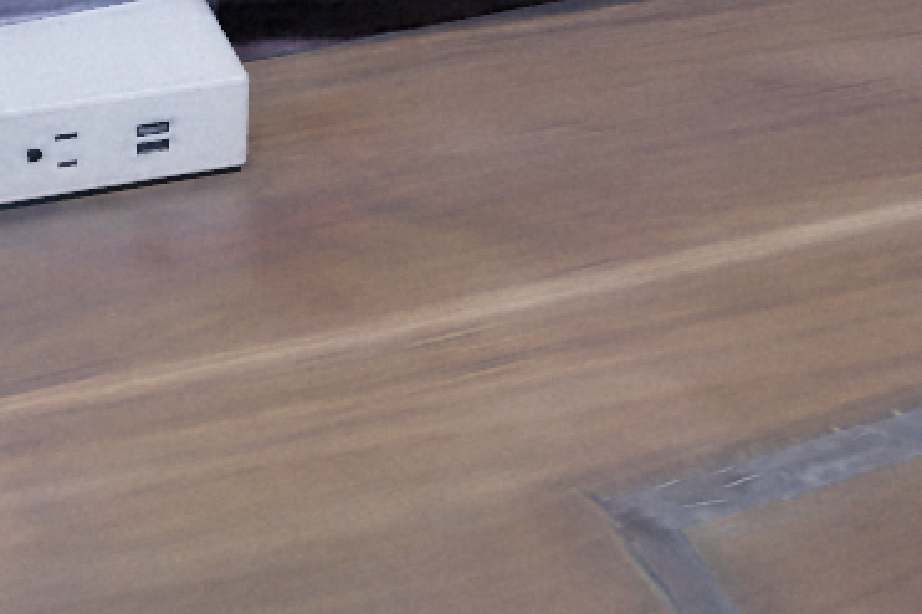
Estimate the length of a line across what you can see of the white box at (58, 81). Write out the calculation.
Real span: about 7.5 cm
Opposite edges: (48, 17), (78, 198)
Span in the image = sqrt((78 - 48)^2 + (198 - 17)^2) = 183 px
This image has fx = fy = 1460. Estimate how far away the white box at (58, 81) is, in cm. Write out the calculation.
Depth = focal length * real span / span in the image = 1460 * 7.5 / 183 = 59.8 cm
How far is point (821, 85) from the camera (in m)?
0.655
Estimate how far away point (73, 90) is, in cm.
54.7
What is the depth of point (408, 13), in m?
0.671
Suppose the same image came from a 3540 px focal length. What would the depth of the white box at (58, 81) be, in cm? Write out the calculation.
Depth = focal length * real span / span in the image = 3540 * 7.5 / 183 = 145.1 cm
